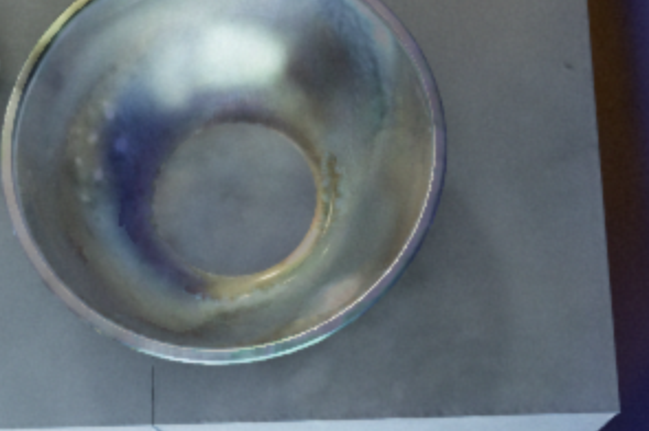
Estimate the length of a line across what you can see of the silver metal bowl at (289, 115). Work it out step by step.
Physical size ≈ 19.6 cm
Edge pixels: (0, 153), (446, 153)
Size in the image = 446 − 0 = 446 px
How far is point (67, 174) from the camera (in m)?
0.619
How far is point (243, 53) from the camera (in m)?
0.646
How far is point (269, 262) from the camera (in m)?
0.638
